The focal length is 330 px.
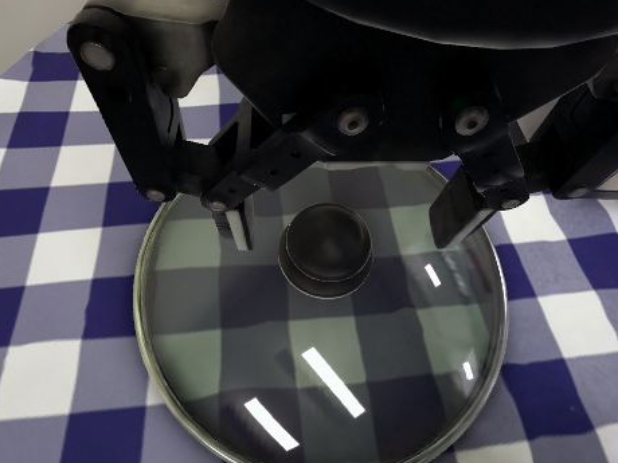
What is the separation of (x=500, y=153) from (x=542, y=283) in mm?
203

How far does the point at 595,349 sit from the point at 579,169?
18.9cm

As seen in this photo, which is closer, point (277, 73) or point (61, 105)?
point (277, 73)

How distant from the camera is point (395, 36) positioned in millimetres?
64

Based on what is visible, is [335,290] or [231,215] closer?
[231,215]

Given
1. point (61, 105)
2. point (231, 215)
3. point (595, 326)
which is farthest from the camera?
point (61, 105)

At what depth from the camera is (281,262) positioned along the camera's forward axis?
7.90 inches

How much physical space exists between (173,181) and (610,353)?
0.285 metres

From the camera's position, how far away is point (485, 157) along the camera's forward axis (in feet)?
0.290

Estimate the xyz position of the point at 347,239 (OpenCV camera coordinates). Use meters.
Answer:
(0.020, 0.004, 0.182)

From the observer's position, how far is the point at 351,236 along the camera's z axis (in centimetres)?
18.3

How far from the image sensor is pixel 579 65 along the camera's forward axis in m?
0.071

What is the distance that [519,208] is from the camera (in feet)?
0.886

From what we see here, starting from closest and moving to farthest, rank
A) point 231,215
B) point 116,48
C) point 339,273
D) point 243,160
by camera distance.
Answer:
point 116,48, point 243,160, point 231,215, point 339,273

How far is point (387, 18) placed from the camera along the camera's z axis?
0.039 m

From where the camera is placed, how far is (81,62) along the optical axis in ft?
0.206

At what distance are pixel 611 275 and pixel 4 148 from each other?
1.580 ft

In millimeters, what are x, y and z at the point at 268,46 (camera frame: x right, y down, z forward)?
(-8, -36, 64)

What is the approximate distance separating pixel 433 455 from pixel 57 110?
382 mm

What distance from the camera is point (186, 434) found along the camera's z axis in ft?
0.614

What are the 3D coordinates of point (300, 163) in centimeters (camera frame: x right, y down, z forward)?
(-0.3, -1.8, 8.6)

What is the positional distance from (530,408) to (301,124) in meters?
0.230

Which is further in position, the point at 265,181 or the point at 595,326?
the point at 595,326
